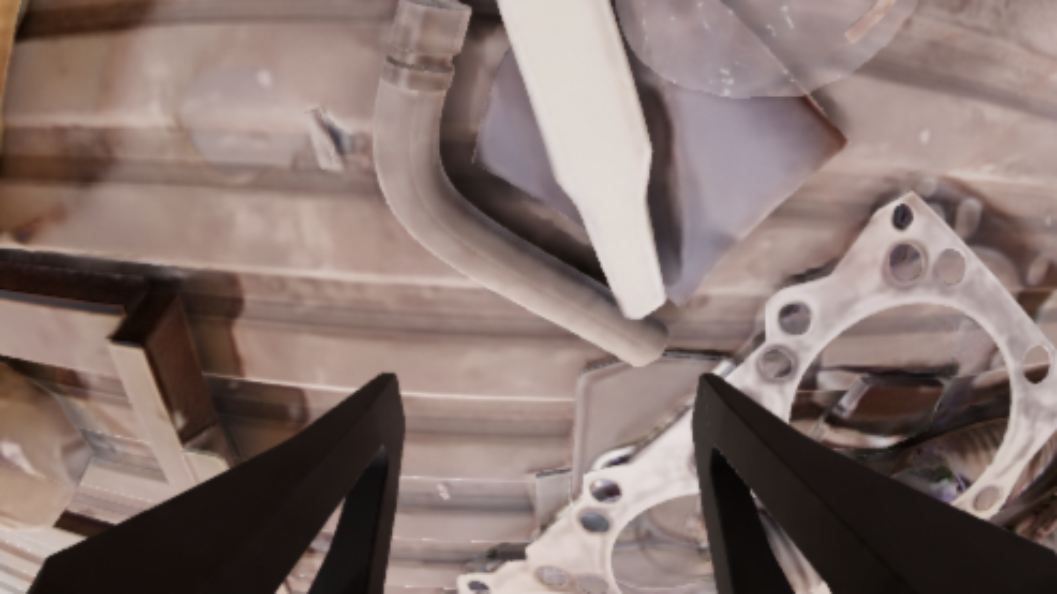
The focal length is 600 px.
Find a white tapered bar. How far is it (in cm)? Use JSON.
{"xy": [569, 26], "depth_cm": 22.6}
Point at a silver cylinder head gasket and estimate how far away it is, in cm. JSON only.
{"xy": [974, 294], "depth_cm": 28.9}
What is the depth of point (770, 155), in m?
0.27
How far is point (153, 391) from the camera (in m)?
0.26
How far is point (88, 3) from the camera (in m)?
0.21
